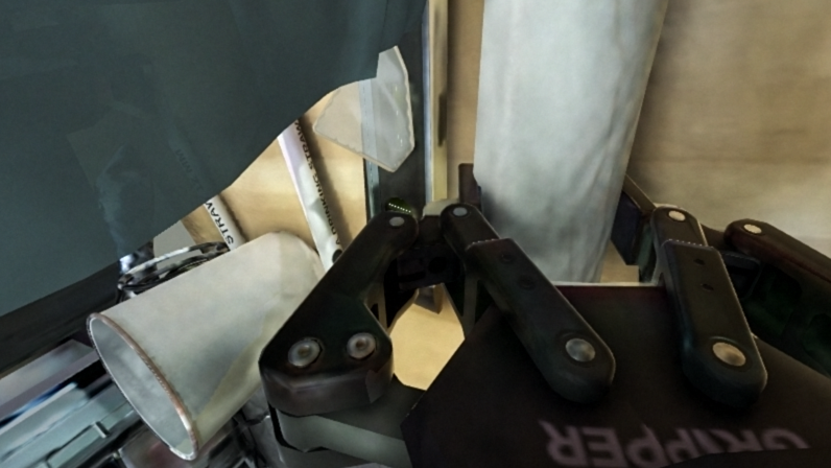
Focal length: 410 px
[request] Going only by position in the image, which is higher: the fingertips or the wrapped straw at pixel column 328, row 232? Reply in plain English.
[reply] The fingertips are higher in the image.
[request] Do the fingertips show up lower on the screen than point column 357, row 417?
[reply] No.
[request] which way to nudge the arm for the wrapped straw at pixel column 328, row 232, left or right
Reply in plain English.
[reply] Left, no doubt.
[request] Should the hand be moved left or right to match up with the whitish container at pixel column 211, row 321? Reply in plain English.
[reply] For the whitish container, it's left.
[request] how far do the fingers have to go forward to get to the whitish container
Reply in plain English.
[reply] 1.5 cm ahead.
